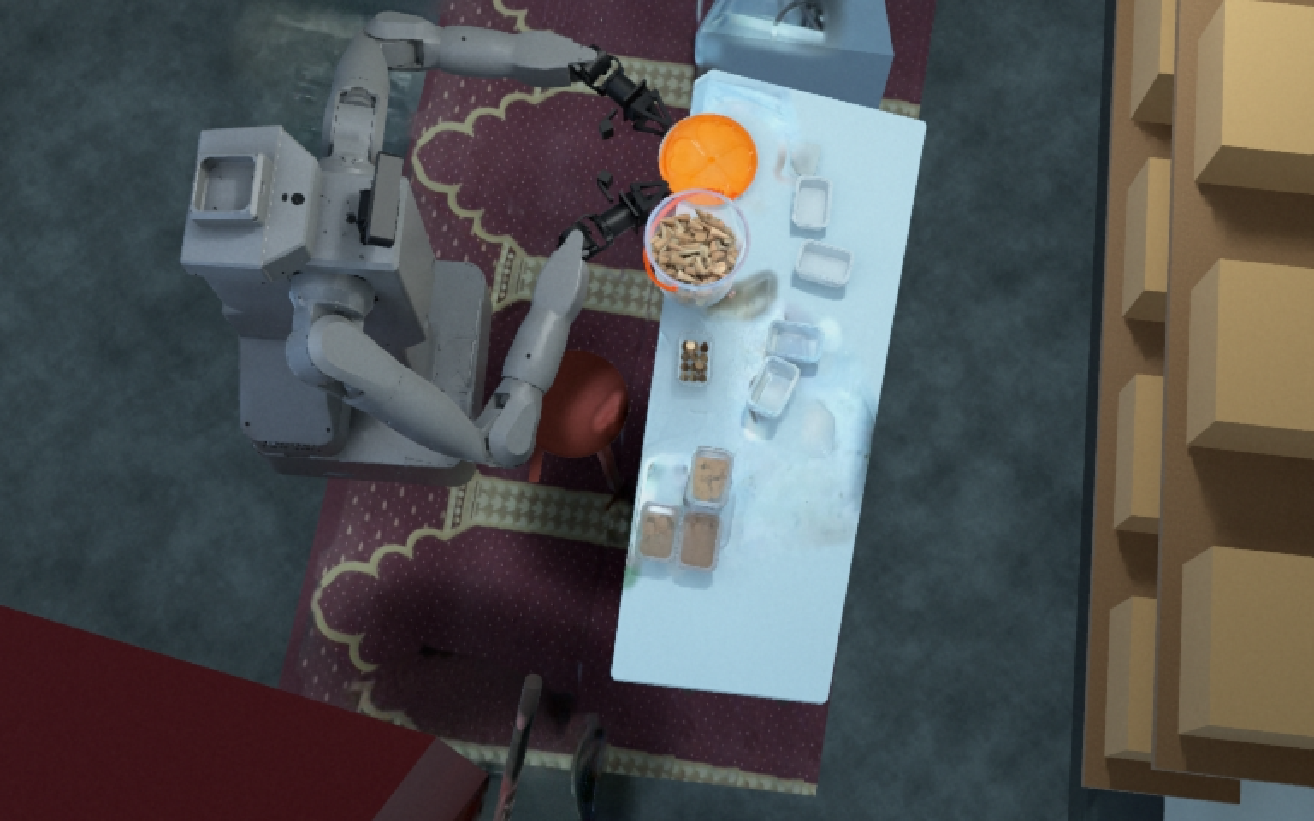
<question>Estimate the distance that separates the clear bucket near <673, 288> and the filled container near <714, 460>.</question>
<answer>About 0.34 m apart.</answer>
<question>Tell me the width of the clear bucket near <673, 288> in the real world.</question>
<answer>roughly 0.22 m</answer>
<question>How far away does the clear bucket near <673, 288> sit from the point where this was shot?</question>
<answer>I'd say 3.26 m.</answer>
